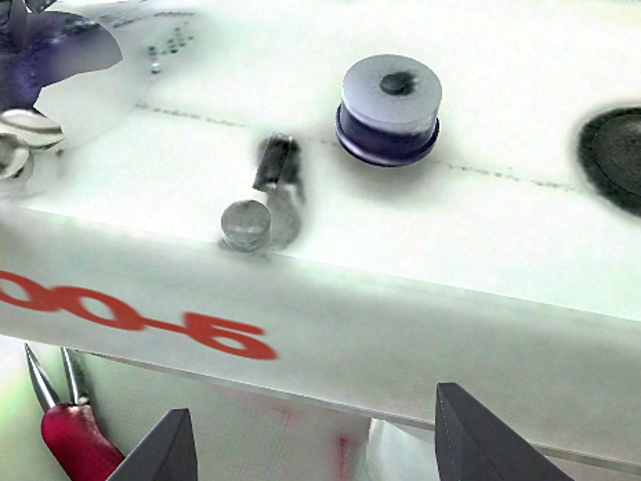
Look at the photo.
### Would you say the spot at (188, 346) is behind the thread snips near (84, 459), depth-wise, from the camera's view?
no

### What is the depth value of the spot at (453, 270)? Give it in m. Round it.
0.16 metres

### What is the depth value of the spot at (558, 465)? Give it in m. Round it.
0.24 metres

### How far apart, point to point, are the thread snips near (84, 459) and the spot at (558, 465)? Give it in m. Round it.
0.24 metres

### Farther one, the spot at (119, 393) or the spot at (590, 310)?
the spot at (119, 393)

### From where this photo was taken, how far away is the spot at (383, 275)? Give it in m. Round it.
0.16 metres

